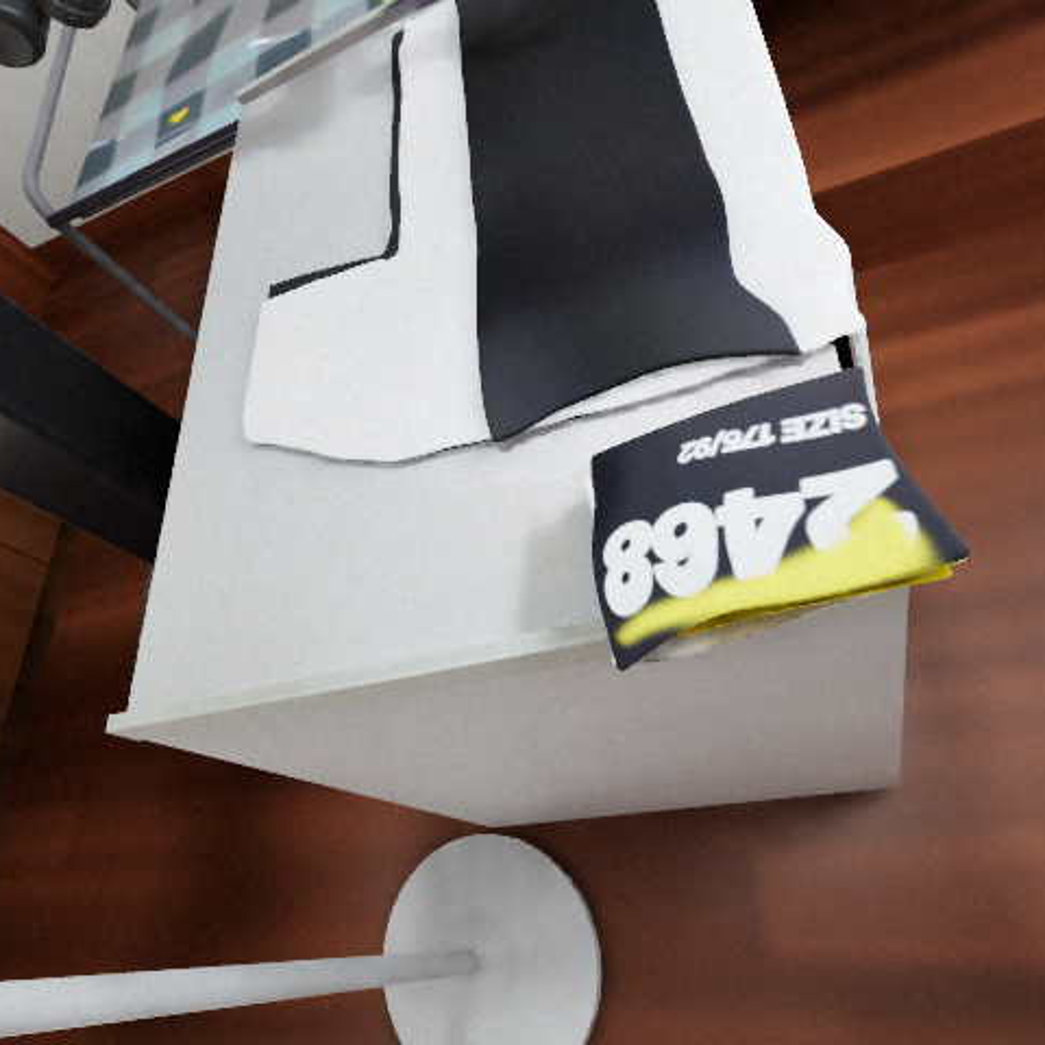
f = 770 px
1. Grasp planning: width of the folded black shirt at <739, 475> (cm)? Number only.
16.5
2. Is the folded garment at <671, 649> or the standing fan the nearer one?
folded garment
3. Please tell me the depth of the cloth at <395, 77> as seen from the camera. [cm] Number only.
87.2
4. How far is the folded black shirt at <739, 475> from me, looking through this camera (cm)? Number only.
42.5
